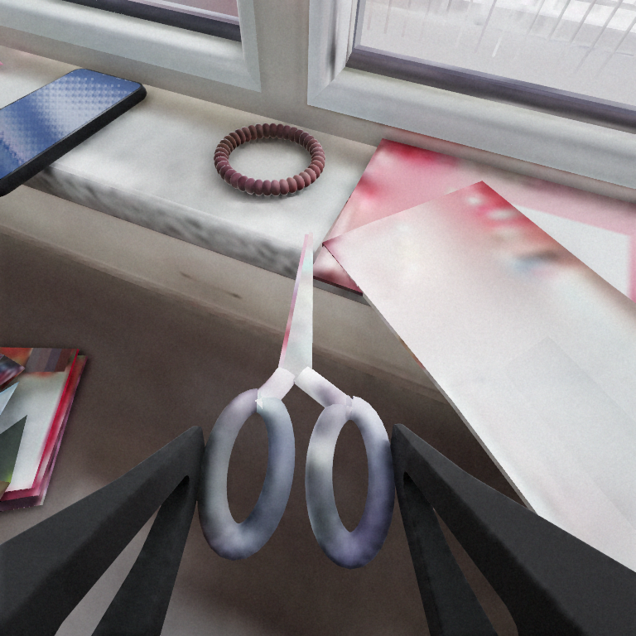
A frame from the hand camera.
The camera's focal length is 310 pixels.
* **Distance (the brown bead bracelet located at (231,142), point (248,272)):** 10.4cm
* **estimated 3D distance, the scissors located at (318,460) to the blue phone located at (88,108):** 32.2cm
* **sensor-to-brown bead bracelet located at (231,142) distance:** 24.0cm
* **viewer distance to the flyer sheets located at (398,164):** 23.6cm
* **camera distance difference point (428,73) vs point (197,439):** 13.6cm
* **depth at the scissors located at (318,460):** 10.2cm
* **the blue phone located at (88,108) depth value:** 25.2cm
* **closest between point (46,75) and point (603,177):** Point (603,177)
